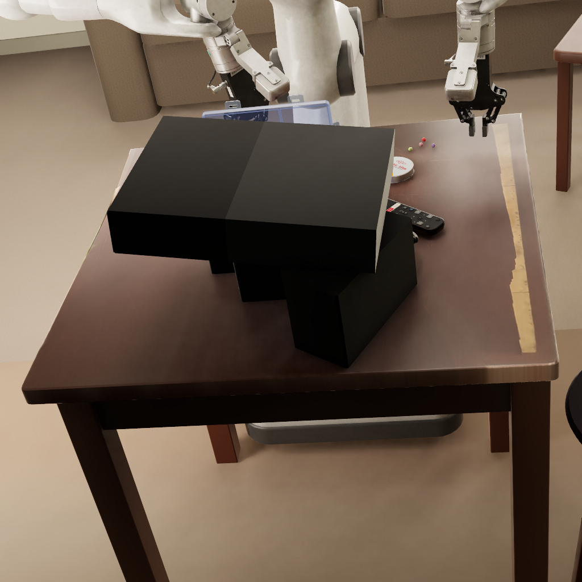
Could you tell me how far apart pixel x=158, y=354 and the black rectangular box at x=364, y=305 really are? Tell me briefly. Answer: approx 0.29 meters
Of the black rectangular box at x=364, y=305 and pixel x=345, y=54, which lies nearer to the camera? Tell me briefly. Answer: the black rectangular box at x=364, y=305
what depth is pixel x=374, y=559 at
Tell me briefly. Answer: About 1.93 meters.
How much is the distance from pixel x=227, y=32 to pixel x=11, y=421? Tell me briefly. Answer: approx 1.30 meters
